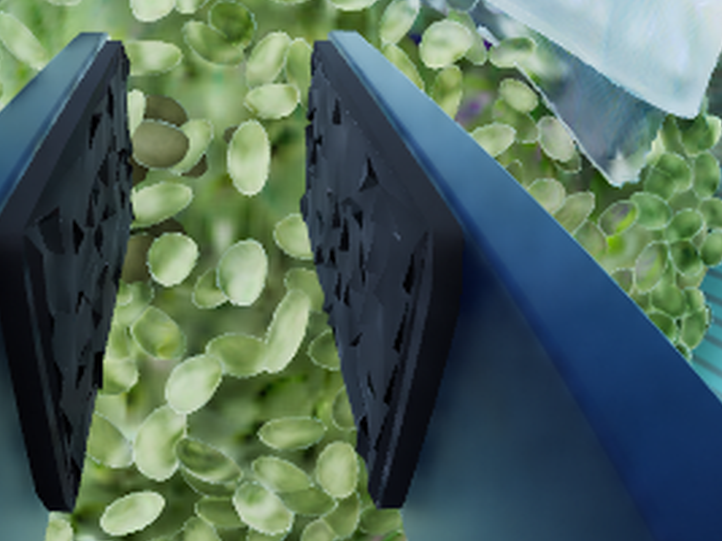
I'd like the distance from the camera to point <9, 512>. Tell me briefly.
Answer:
I'd say 38 millimetres.
How far from the camera would you say point <63, 215> is? Tell me briefly.
Answer:
The depth is 45 millimetres.
Pick the farther one: point <109, 112> or point <690, 282>. Tell me briefly.
Answer:
The farther one is point <690, 282>.
Of point <431, 390> and point <339, 509>, which lies nearer to the camera? Tell me briefly.
Answer:
Point <431, 390> is closer.
From where this photo was taken, how far away is point <717, 31>? Tell me briefly.
Answer:
About 167 millimetres from the camera.
